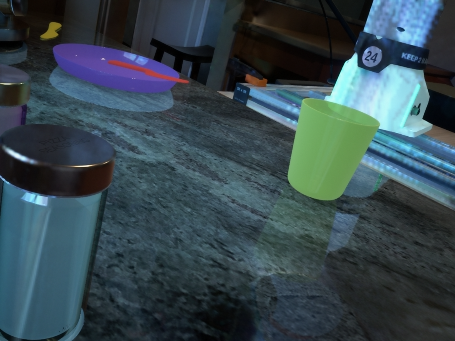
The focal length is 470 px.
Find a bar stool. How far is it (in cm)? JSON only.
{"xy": [184, 54], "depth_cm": 268.3}
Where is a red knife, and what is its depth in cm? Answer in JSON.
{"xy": [134, 68], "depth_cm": 71.7}
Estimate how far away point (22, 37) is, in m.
0.721
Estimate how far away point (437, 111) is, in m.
1.244
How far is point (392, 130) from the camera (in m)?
0.785
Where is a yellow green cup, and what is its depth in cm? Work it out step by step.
Location: (320, 152)
Endpoints: (294, 140), (360, 162)
Apparent size = √((360 − 294)² + (162 − 140)²) = 70 px
True size ≈ 6.5 cm
Distance from the camera = focal length × true size ÷ apparent size = 470 × 6.5 ÷ 70 = 43.6 cm
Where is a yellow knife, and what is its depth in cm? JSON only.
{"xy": [50, 34], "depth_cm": 85.1}
